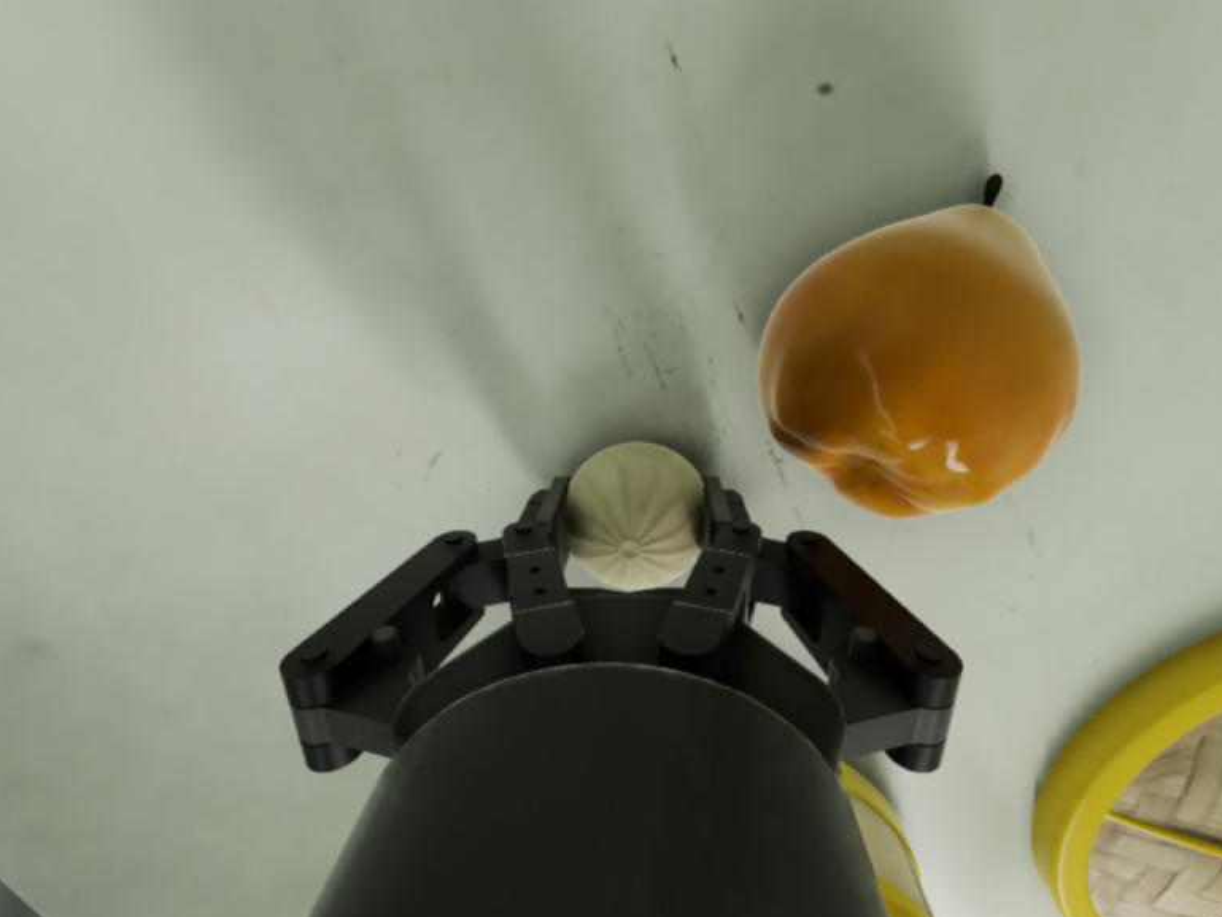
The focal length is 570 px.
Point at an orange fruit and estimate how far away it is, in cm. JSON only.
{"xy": [957, 402], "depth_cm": 12.4}
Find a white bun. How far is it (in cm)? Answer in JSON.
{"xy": [631, 545], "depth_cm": 17.6}
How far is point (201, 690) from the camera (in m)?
0.245
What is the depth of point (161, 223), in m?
0.181
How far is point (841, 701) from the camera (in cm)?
11.2
